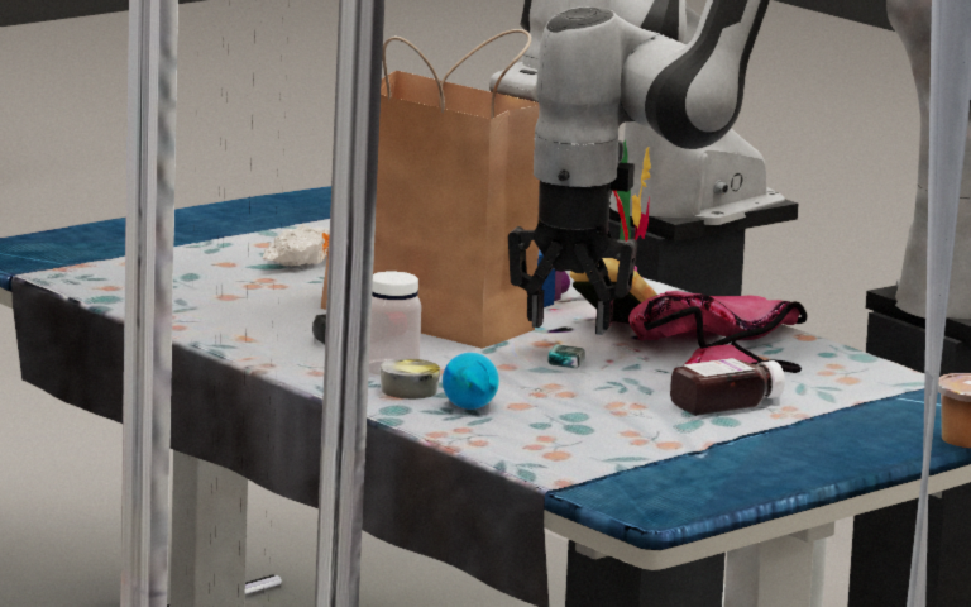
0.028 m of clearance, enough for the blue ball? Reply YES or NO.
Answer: NO
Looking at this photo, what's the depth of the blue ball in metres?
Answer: 4.02 m
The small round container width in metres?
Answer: 0.06 m
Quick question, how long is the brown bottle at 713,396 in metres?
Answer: 0.11 m
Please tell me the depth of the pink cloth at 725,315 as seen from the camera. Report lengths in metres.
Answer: 4.28 m
